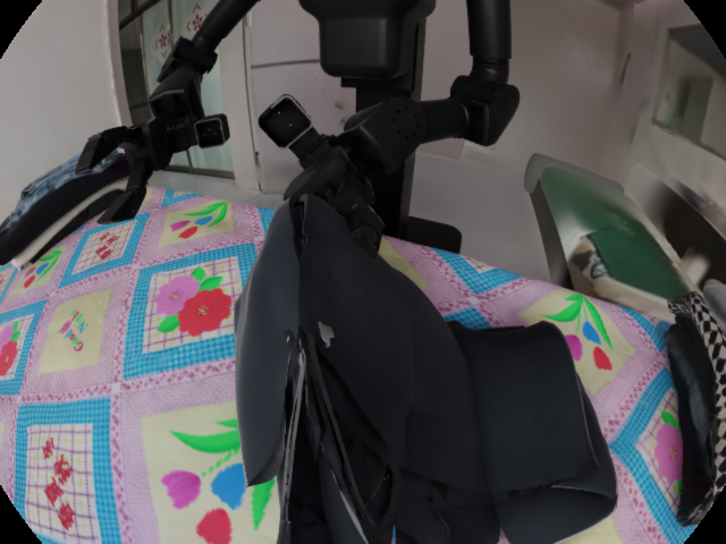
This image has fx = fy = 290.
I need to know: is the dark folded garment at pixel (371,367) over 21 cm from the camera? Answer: No
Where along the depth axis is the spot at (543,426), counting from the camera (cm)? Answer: About 18.5 cm
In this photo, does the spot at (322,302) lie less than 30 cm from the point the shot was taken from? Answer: Yes
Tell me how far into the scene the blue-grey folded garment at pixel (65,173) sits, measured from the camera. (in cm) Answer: About 42.0 cm
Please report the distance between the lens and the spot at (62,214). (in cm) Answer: About 43.8 cm
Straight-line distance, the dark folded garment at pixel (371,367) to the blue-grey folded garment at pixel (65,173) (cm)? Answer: About 85.5 cm
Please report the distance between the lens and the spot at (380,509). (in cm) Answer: About 11.6 cm
